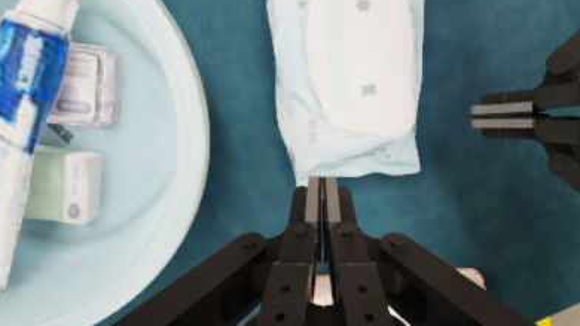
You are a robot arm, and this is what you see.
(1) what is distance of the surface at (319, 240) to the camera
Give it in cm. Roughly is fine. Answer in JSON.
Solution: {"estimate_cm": 14}
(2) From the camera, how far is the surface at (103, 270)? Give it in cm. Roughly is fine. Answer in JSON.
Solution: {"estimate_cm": 24}
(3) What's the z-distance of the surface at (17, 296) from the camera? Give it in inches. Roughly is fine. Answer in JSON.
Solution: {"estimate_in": 10}
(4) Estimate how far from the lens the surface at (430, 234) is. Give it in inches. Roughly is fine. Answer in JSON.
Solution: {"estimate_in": 12}
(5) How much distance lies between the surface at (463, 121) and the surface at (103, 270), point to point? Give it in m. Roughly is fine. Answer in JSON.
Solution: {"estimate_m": 0.30}
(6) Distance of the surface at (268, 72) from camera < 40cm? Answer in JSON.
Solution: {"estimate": true}
